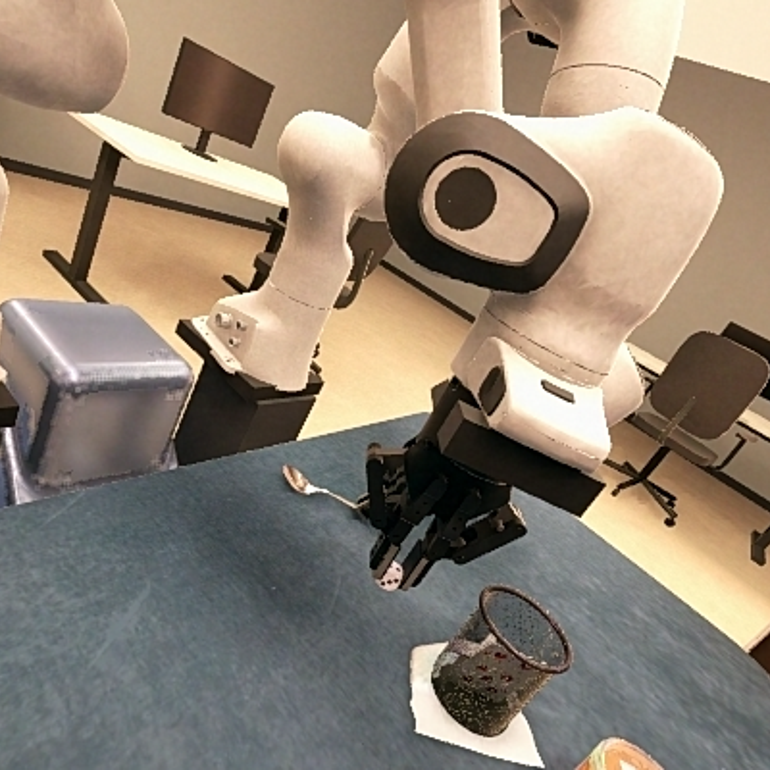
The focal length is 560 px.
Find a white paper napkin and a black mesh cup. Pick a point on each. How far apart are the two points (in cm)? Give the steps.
White paper napkin: at (439, 728), depth ≈ 47.2 cm
Black mesh cup: at (480, 674), depth ≈ 46.9 cm
Gap across the image ≈ 5.8 cm
Depth gap = 47.2 - 46.9 = 0.3 cm
Straight-line distance = √(gap across the image² + depth gap²) = √(5.8² + 0.3²) = 5.8 cm
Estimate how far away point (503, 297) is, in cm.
33.2
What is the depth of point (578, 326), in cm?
31.5
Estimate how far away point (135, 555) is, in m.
0.493
